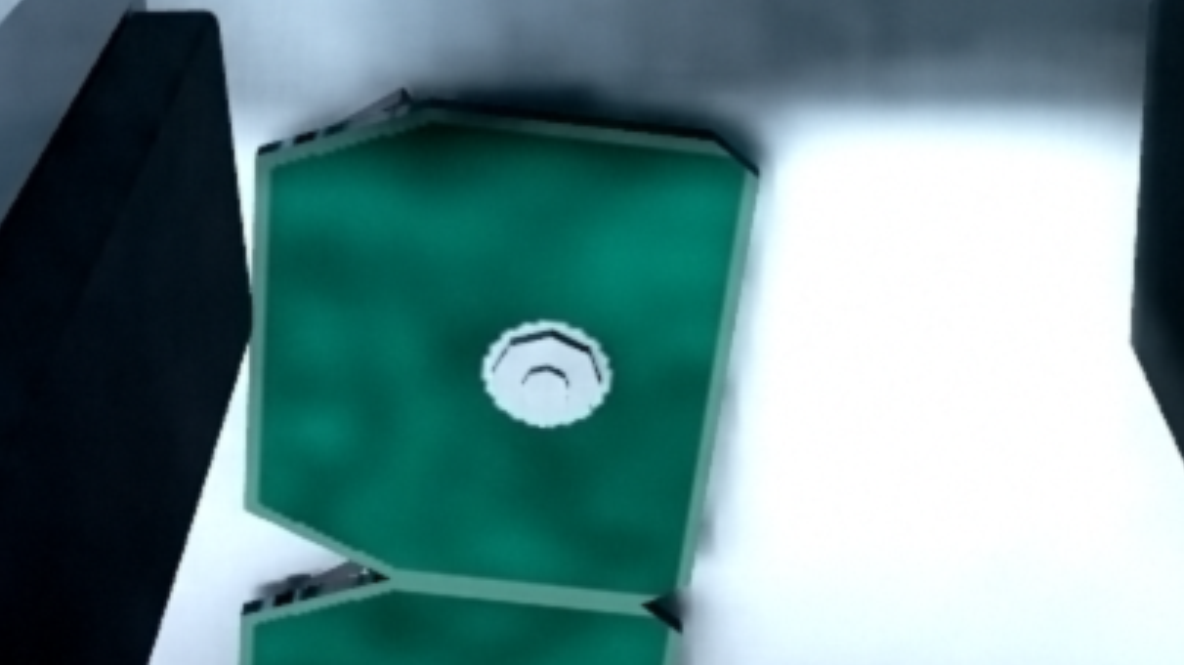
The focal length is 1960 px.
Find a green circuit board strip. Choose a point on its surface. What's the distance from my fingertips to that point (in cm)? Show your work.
Where the fingertips would meet: pixel (687, 160), depth ≈ 7.7 cm
Green circuit board strip: pixel (487, 250), depth ≈ 9.6 cm
Ahead = object depth − fingertip depth = 9.6 − 7.7 = 1.9 cm
Right of the fingertips ≈ -1.0 cm
Down from the fingertips ≈ 0.5 cm
Distance = √(ahead² + right² + down²) = √(1.9² + (-1.0)² + 0.5²) = 2.2 cm
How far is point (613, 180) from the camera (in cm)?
9.4
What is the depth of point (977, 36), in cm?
9.3
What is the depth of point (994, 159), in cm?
9.6
